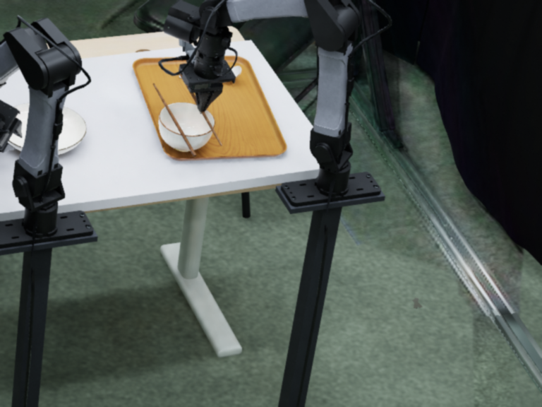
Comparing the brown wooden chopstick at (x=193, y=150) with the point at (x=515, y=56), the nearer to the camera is the brown wooden chopstick at (x=193, y=150).
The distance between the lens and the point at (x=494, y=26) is 5.26 meters.
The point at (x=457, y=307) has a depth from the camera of 5.18 meters.
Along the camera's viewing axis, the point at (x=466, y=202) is 5.53 meters out.
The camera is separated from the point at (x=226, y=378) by 4.87 meters.
